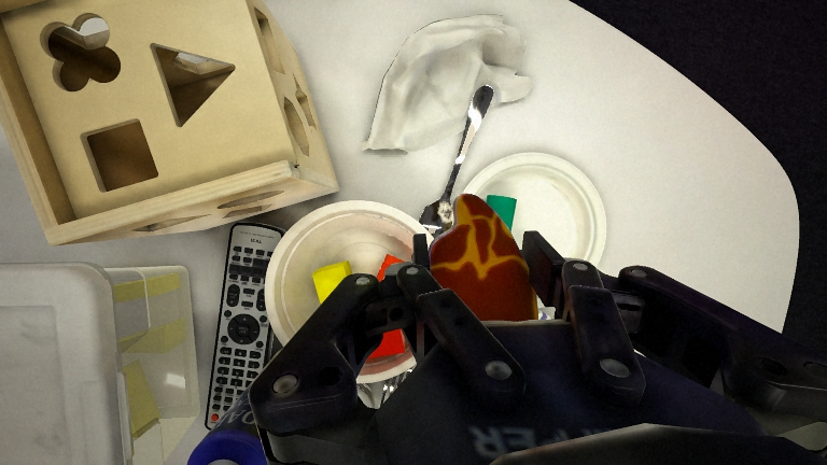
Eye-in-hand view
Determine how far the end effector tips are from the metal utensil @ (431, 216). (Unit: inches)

~6.2 in

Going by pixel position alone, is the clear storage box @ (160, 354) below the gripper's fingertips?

yes

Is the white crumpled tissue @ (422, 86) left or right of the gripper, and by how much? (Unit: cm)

left by 2.1 cm

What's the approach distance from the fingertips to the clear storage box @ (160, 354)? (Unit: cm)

~5.8 cm

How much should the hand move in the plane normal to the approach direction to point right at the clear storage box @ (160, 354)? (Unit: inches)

left by 9.5 in / down by 5.0 in

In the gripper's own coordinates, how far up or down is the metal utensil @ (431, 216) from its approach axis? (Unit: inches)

down by 1.5 in

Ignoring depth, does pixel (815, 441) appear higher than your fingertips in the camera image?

no

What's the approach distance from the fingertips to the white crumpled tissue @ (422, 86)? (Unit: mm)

~174 mm

